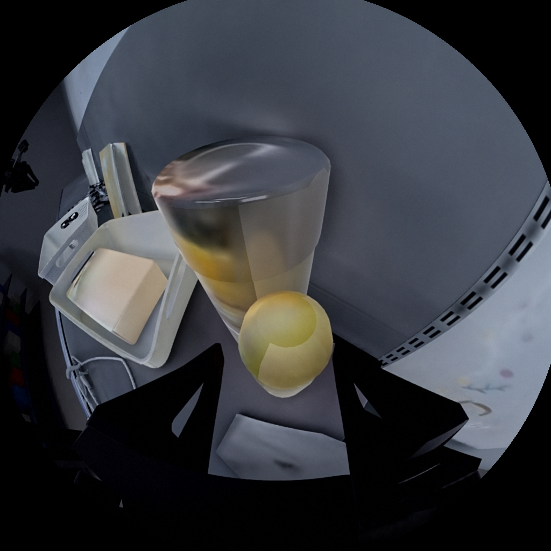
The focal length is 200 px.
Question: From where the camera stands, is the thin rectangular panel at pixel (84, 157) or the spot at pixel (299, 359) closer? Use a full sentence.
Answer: Measured from the camera, the closer of the thin rectangular panel at pixel (84, 157) and the spot at pixel (299, 359) is the spot at pixel (299, 359).

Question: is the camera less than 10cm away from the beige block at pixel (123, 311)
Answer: no

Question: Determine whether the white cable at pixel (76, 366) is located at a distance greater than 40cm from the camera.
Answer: no

